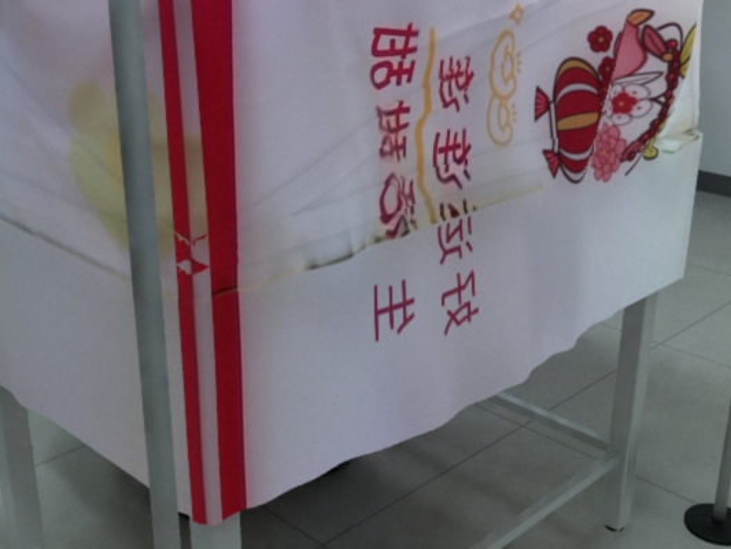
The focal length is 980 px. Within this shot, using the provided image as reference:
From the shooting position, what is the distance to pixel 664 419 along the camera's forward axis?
2188 millimetres

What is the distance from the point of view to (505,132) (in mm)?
1194

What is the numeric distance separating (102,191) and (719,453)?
1.569 meters

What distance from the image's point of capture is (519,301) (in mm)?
1240

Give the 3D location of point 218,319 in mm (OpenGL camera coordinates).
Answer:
(-138, -42, -920)

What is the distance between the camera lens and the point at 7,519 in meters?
1.462

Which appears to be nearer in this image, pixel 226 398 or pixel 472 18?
pixel 226 398

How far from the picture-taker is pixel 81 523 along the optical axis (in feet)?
5.946

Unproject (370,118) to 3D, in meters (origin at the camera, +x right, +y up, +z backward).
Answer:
(0.006, 0.162, -1.020)

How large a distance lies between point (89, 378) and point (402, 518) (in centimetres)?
91.8

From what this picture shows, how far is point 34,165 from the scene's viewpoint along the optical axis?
101.5 centimetres

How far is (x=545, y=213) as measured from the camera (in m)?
1.266

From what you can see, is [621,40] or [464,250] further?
[621,40]

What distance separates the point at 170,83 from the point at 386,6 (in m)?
0.267

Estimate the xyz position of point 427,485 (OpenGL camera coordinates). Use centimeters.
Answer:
(12.2, -41.6, -193.8)

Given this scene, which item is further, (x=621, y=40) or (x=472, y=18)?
(x=621, y=40)

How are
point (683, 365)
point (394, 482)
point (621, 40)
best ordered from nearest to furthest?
point (621, 40), point (394, 482), point (683, 365)

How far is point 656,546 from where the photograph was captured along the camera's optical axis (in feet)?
5.778

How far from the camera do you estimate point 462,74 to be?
111.0 centimetres

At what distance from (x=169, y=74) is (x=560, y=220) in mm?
636

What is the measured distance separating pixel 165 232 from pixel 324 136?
0.188 meters

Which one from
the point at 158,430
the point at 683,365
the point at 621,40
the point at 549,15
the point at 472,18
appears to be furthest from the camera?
the point at 683,365

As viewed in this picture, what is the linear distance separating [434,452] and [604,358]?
63.8cm
